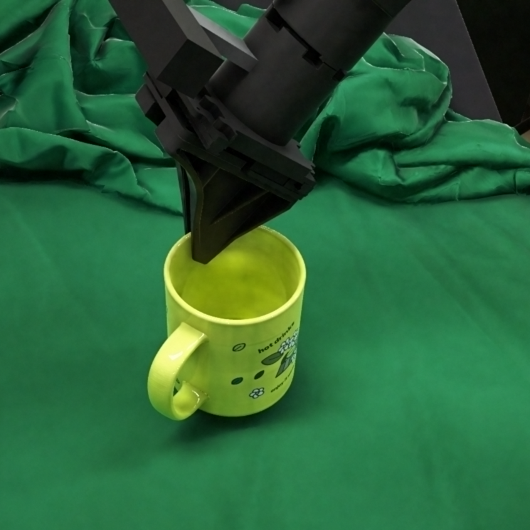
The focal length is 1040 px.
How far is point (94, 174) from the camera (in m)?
0.82
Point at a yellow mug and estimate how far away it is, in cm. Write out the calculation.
Position in the image: (246, 332)
Endpoints: (166, 316), (298, 332)
Span in the image = √((298 - 166)² + (332 - 316)²) = 133 px
Physical span ≈ 8.2 cm
Depth = focal length × physical span / span in the image = 1040 × 8.2 / 133 = 64.1 cm
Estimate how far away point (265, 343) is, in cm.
62.3
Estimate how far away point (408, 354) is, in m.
0.74
